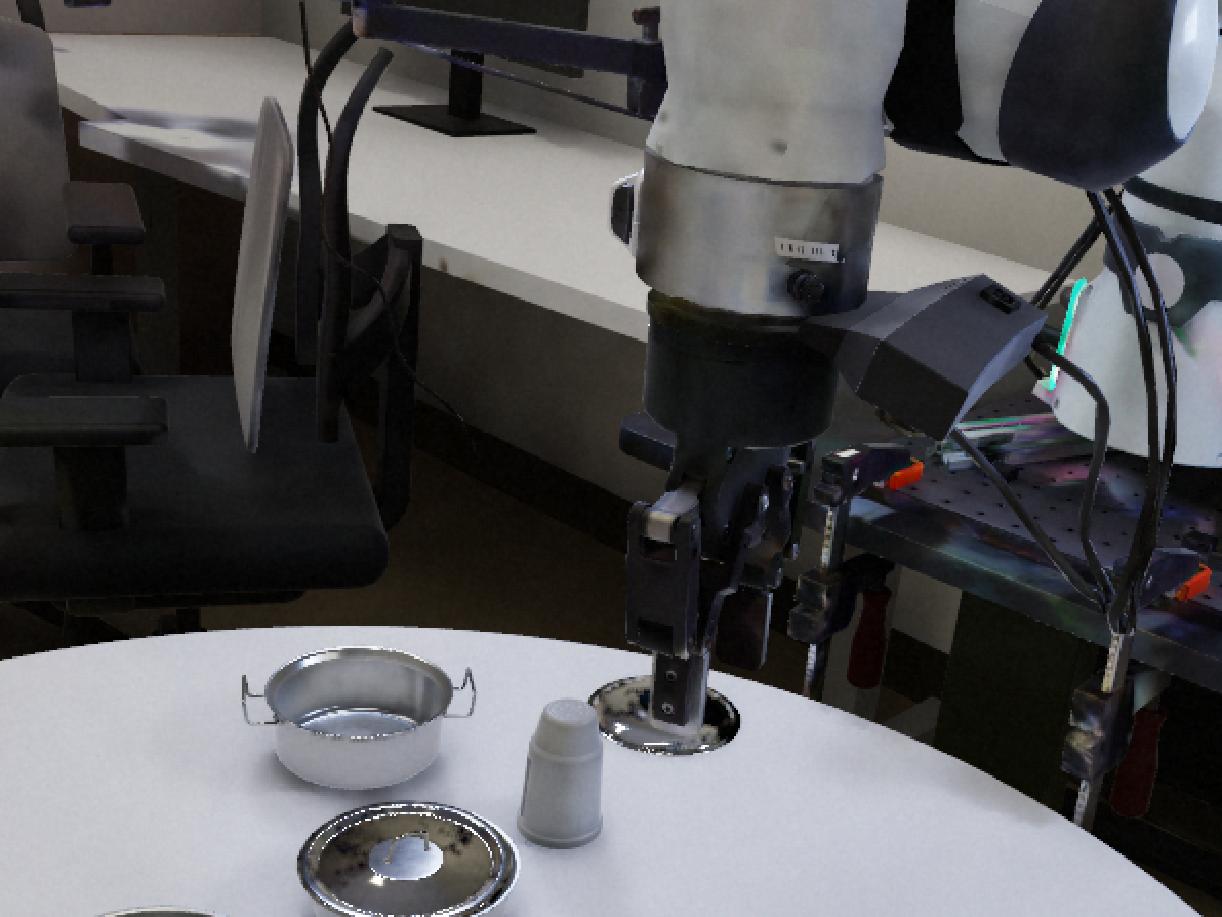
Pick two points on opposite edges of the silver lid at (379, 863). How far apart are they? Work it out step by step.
True span ≈ 9.8 cm
Edges: (297, 863), (512, 863)
Span in pixels = 512 − 297 = 215 px
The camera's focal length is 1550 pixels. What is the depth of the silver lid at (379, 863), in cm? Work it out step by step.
Depth = focal length × true span ÷ span in pixels = 1550 × 9.8 ÷ 215 = 70.7 cm
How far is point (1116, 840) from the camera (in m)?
2.15
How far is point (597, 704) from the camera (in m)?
0.94
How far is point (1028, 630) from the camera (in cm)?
101.3
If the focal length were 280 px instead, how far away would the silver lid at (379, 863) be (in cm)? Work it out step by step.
Depth = focal length × true span ÷ span in pixels = 280 × 9.8 ÷ 215 = 12.8 cm
